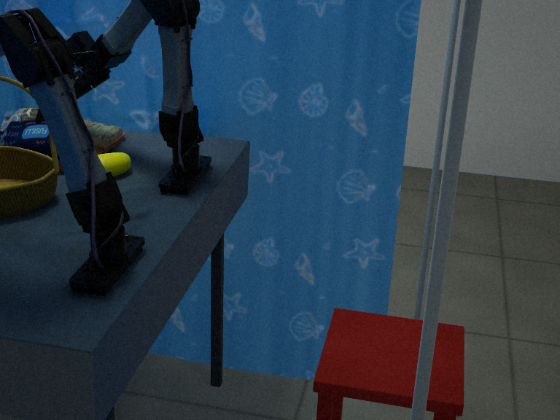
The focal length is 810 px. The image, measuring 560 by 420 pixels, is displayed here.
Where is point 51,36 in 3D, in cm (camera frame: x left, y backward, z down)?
(39.1, -137.0, -29.7)

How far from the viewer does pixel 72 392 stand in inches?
50.09

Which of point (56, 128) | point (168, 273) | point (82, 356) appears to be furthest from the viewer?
point (168, 273)

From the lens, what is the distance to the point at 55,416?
130.3cm

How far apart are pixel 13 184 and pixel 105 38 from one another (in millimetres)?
393

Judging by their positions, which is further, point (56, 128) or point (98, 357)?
point (56, 128)

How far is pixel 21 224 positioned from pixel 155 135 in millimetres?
607

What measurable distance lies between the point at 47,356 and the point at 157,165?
0.778 m

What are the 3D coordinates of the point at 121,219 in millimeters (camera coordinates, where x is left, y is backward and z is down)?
(279, -1411, 16)

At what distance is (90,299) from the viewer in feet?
4.494

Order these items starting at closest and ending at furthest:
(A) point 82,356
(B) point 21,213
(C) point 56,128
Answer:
(A) point 82,356
(C) point 56,128
(B) point 21,213

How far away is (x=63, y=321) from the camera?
130.4 cm

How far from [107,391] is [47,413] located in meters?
0.101

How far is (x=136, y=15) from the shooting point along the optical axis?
5.816 feet

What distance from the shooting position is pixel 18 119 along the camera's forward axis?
1894 mm

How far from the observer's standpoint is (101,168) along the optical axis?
55.51 inches

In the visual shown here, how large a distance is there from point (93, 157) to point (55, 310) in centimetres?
27.0

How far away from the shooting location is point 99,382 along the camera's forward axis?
4.198ft

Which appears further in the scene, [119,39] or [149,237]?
[119,39]

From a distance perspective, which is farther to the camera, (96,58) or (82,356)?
(96,58)

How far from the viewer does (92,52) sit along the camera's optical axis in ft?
6.080

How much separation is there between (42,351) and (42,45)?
50.6 cm

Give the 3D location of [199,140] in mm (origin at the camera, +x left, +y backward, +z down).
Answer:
(185, -1851, -160)
